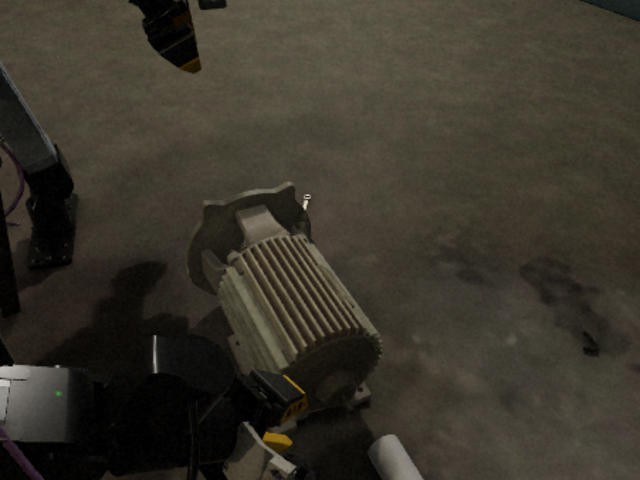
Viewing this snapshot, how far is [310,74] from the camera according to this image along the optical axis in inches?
63.73

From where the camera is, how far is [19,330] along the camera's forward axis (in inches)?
34.46

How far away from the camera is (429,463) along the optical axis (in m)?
0.734

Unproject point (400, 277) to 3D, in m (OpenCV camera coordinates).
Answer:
(0.141, 0.066, 0.998)

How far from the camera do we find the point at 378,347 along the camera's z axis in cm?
73.3

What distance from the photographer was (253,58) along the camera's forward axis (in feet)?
5.516

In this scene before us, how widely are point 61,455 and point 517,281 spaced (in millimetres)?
798

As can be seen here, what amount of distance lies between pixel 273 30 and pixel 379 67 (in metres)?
0.409

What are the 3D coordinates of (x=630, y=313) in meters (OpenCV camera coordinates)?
(0.525, 0.123, 0.955)

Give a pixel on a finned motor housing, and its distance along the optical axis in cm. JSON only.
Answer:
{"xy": [237, 235], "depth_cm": 85.6}

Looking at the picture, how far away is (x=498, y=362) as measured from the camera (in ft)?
2.833

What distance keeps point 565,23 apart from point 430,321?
1.626 m

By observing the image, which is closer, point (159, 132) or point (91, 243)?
point (91, 243)

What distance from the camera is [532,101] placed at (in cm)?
155.7

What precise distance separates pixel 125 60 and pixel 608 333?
140.0 centimetres

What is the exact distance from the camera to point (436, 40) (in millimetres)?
1867

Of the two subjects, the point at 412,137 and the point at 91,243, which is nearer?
the point at 91,243

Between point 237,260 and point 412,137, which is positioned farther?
point 412,137
